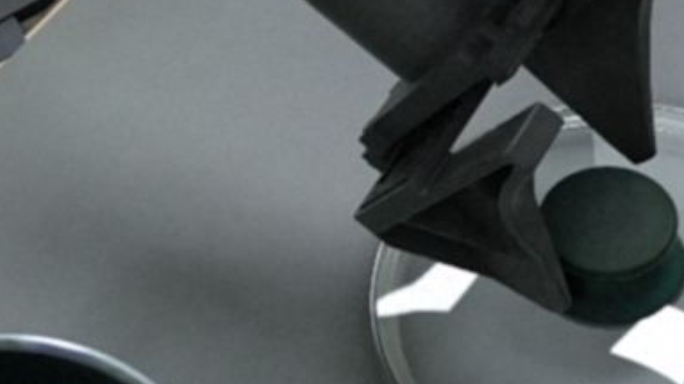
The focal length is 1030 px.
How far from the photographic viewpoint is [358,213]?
37.9 cm

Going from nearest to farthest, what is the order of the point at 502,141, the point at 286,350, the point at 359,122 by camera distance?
1. the point at 502,141
2. the point at 286,350
3. the point at 359,122

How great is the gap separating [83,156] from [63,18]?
0.409ft

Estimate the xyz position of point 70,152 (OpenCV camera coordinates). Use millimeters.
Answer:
(-154, -22, 573)

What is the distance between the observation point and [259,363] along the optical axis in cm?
46.8

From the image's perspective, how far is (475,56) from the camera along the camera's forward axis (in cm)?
31.8

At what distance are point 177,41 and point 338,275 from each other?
0.666ft

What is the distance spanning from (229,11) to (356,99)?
0.115 m

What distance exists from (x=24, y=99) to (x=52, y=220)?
0.338ft

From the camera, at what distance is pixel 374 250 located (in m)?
0.493

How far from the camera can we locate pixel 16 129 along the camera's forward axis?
1.949 feet

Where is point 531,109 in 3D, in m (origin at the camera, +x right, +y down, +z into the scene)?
(0.054, -0.024, 0.304)

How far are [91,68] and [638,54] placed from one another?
34.1 centimetres

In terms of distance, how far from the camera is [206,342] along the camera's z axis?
0.480 m

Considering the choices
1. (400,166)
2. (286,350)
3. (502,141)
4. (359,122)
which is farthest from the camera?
(359,122)

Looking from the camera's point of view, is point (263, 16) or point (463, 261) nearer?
point (463, 261)

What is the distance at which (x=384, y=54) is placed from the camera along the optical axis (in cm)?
35.2

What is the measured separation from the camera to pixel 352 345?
1.524ft

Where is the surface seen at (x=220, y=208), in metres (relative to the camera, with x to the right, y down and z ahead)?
(-0.063, 0.008, 0.527)

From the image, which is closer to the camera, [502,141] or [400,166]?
[502,141]

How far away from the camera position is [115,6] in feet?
2.113

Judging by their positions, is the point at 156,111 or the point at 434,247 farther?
the point at 156,111

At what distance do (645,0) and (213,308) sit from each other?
0.237m
